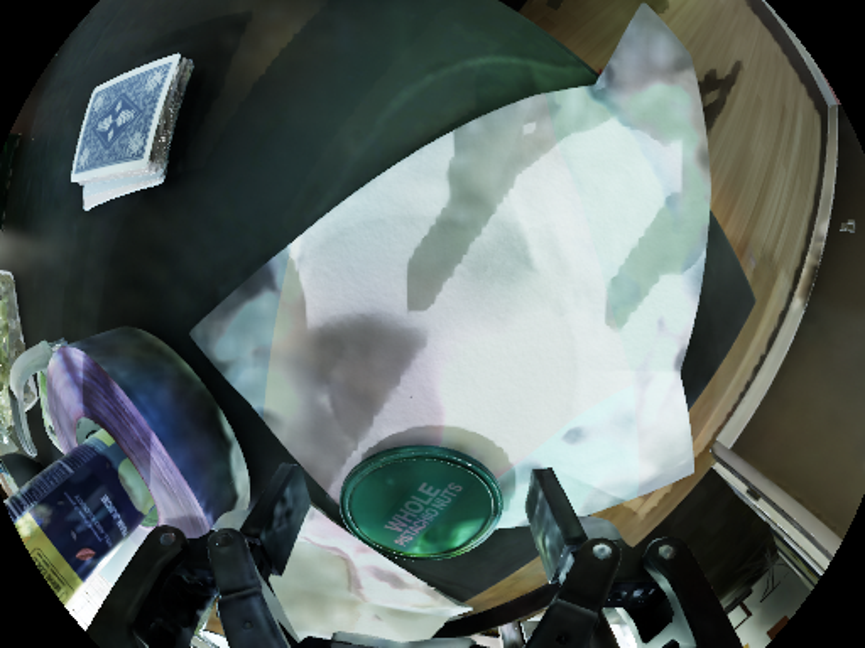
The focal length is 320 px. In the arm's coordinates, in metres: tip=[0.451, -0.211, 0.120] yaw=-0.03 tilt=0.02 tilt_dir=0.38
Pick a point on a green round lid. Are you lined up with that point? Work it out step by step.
Green round lid: pixel (421, 491)
Where the gripper would land: (418, 435)
Gap right in the image ≈ 0.001 m
Gap up in the image ≈ -0.031 m
Image right, in the arm's axes = (cos(yaw), sin(yaw)) = (cos(-0.03), sin(-0.03)) = (1.000, -0.030)
Image up, in the arm's axes = (-sin(yaw), cos(yaw)) = (0.030, 1.000)
Move = gap right × image right + gap up × image up = 0.001 × (1.000, -0.030) + (-0.031) × (0.030, 1.000) = (0.000, -0.031) m
Target = tip + move = (0.451, -0.211) + (0.000, -0.031) = (0.451, -0.242) m
Distance to move = √(0.000² + (-0.031)²) = 0.031 m
Lined up (within 0.02 m)? 0.031 ≥ 0.02, so no
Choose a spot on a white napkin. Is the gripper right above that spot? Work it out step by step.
White napkin: pixel (566, 270)
Where the gripper would land: (418, 435)
Gap right in the image ≈ 0.064 m
Gap up in the image ≈ 0.077 m
Image right, in the arm's axes = (cos(yaw), sin(yaw)) = (cos(-0.03), sin(-0.03)) = (1.000, -0.030)
Image up, in the arm's axes = (-sin(yaw), cos(yaw)) = (0.030, 1.000)
Move = gap right × image right + gap up × image up = 0.064 × (1.000, -0.030) + 0.077 × (0.030, 1.000) = (0.066, 0.075) m
Target = tip + move = (0.451, -0.211) + (0.066, 0.075) = (0.517, -0.136) m
Distance to move = √(0.066² + 0.075²) = 0.100 m
Lined up (within 0.02 m)? 0.100 ≥ 0.02, so no
